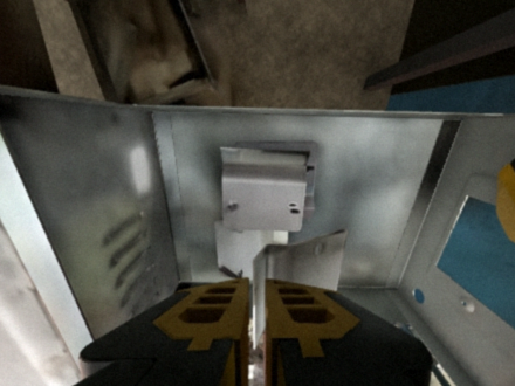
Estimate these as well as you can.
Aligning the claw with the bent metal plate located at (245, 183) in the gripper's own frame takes 0.3 in to the left and 2.1 in up.
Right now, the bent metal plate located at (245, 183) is 2.8 in from the gripper tips.
